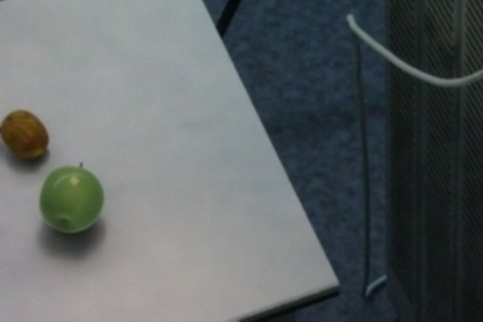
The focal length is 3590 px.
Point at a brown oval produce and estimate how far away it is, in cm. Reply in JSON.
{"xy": [20, 137], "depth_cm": 436.3}
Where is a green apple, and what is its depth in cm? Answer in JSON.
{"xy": [74, 210], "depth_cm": 426.6}
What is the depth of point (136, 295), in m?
4.256
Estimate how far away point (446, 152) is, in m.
4.636
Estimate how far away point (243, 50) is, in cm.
549.7
